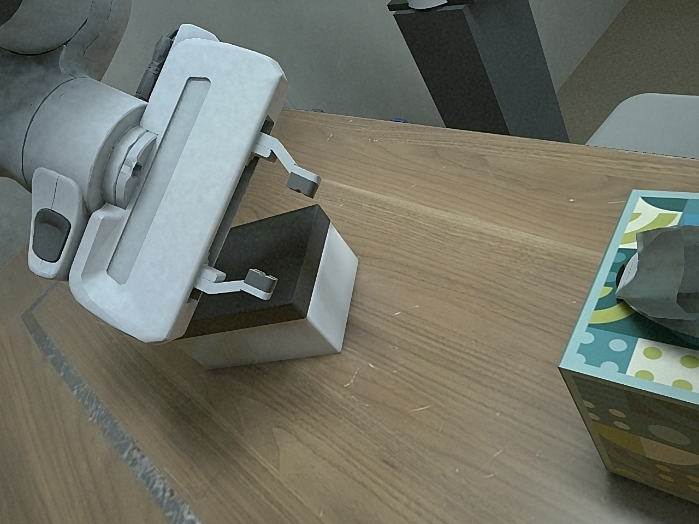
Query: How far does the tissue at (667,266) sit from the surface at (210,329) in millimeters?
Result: 380
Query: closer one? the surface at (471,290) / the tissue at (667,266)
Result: tissue at (667,266)
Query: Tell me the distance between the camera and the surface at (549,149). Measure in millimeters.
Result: 532
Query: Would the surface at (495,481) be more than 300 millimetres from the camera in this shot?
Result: yep
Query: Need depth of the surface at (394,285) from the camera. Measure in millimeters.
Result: 519
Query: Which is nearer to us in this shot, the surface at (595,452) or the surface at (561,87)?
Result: surface at (595,452)
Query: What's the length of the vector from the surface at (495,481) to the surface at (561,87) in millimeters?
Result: 1906
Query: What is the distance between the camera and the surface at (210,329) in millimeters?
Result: 499
